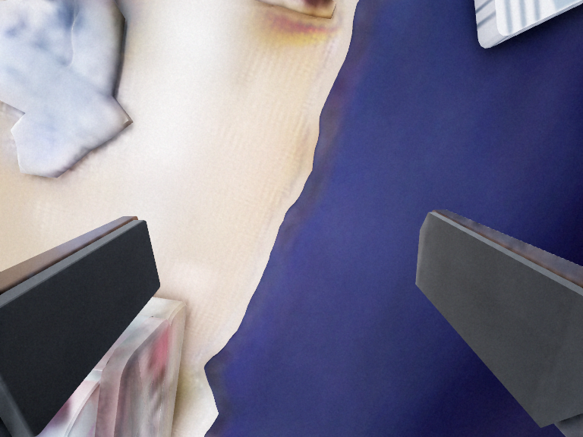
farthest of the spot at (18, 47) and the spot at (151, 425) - the spot at (151, 425)
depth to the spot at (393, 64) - 13.9 cm
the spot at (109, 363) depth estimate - 11.3 cm
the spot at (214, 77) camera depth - 14.2 cm
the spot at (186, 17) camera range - 13.6 cm
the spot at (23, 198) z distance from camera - 15.3 cm
